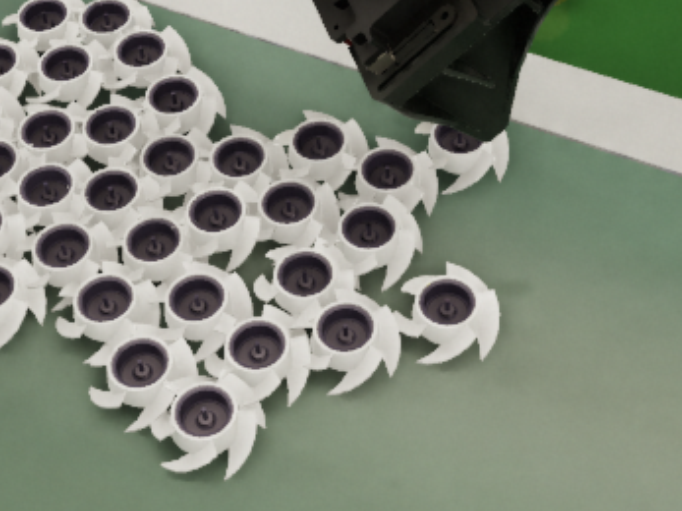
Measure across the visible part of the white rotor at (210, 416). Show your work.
Real size: about 4.0 cm
Edges: (187, 471), (229, 373)
Size in the image = sqrt((229 - 187)^2 + (471 - 373)^2) = 107 px
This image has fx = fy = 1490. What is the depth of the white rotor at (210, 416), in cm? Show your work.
Distance = focal length * real size / size in the image = 1490 * 4.0 / 107 = 55.7 cm
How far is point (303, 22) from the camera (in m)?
0.715
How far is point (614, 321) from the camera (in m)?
0.598
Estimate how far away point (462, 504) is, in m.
0.548
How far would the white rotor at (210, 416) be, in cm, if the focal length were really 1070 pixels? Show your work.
Distance = focal length * real size / size in the image = 1070 * 4.0 / 107 = 40.0 cm
